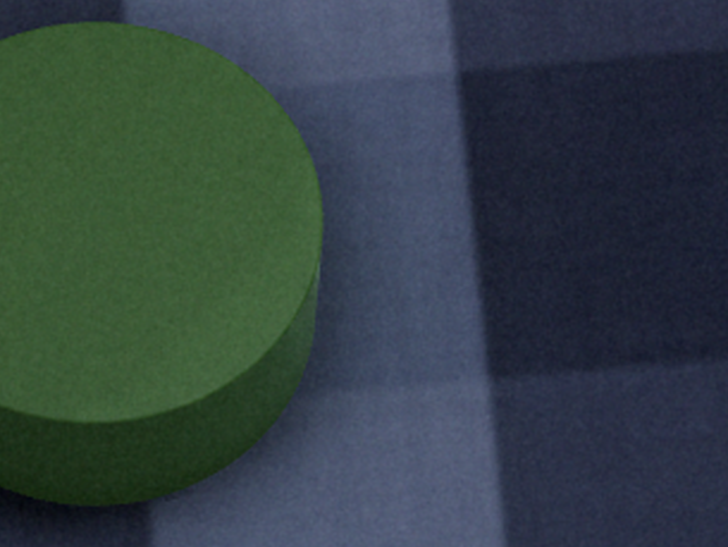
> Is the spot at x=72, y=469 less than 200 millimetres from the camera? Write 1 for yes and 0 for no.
0
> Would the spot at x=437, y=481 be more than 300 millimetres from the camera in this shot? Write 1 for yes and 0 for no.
1
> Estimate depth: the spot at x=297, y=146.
approximately 394 millimetres
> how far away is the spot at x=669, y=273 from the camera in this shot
approximately 414 millimetres
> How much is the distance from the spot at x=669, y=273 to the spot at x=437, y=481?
approximately 38 millimetres
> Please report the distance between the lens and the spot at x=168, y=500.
approximately 398 millimetres
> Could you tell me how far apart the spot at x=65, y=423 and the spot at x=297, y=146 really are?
approximately 42 millimetres
